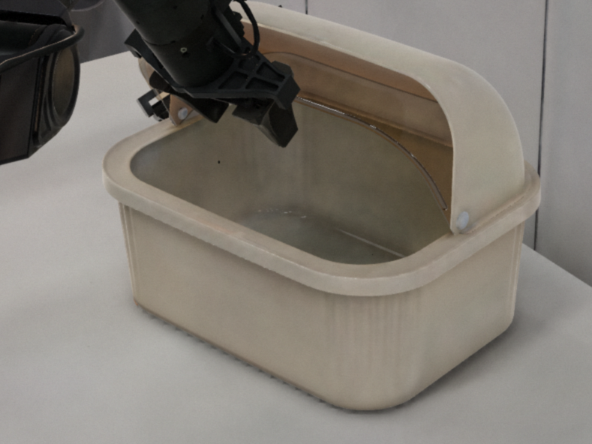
Seen from the camera, the surface at (285, 427) lies at a depth of 4 feet.
Seen from the camera, the surface at (211, 424) lies at a depth of 4 feet.
Seen from the camera, the surface at (54, 114) lies at a depth of 3 feet.
Seen from the camera, the surface at (378, 45) lies at a depth of 4 feet.
Seen from the camera, the surface at (243, 436) lies at a depth of 4 feet.
Seen from the camera, the surface at (107, 275) lies at a depth of 5 feet.
